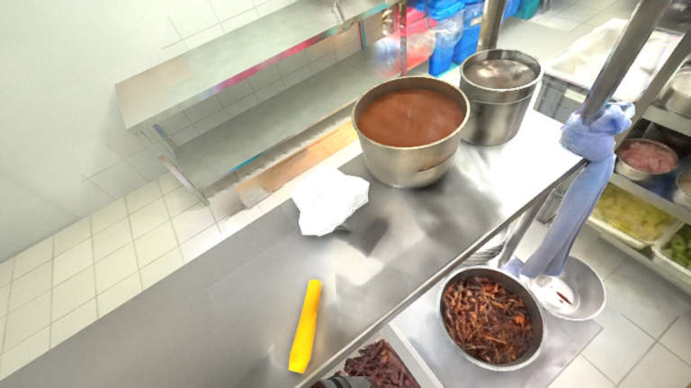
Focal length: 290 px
closer: the point at (496, 350) or the white plastic bag near (326, 211): The white plastic bag near (326, 211)
camera range to the yellow handle near (304, 354): 34.1 centimeters
3D distance between the point at (496, 350) and the yellow handle near (304, 354): 55.3 centimeters
